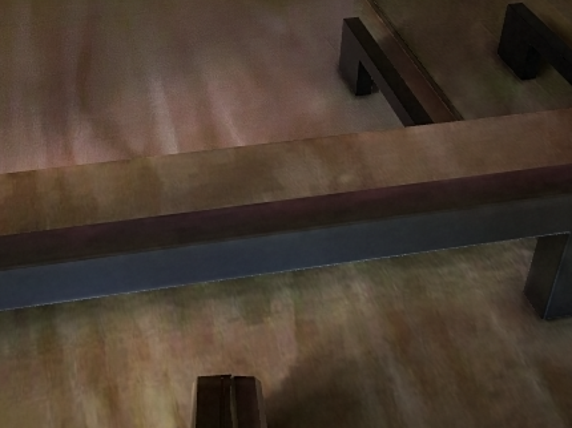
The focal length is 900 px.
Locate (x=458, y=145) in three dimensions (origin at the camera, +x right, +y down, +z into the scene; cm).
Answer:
(4.6, -1.8, 25.0)

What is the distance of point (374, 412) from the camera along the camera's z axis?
17.3 centimetres

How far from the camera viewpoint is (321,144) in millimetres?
248

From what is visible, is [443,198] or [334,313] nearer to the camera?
[443,198]

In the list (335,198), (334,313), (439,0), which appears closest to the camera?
(335,198)

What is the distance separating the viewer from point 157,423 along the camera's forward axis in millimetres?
168

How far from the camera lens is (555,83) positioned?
21.91 inches

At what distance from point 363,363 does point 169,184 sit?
0.076 m

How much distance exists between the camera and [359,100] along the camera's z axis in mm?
536

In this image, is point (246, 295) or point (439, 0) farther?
point (439, 0)

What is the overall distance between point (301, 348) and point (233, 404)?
0.146 feet

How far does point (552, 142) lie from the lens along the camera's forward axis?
0.252m

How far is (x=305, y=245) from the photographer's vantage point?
166mm

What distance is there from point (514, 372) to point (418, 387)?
2.0 cm

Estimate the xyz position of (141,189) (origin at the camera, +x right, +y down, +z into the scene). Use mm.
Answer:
(-37, -6, 228)

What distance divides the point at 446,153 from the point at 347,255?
0.281ft

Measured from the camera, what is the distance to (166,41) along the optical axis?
587mm

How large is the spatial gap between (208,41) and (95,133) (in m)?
0.125

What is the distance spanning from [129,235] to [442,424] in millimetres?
69

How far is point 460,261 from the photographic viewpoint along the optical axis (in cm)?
21.1

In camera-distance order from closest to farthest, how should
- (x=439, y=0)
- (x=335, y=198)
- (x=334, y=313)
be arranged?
(x=335, y=198) < (x=334, y=313) < (x=439, y=0)

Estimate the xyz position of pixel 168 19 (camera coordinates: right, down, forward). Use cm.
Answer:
(-8.0, -13.2, 61.3)
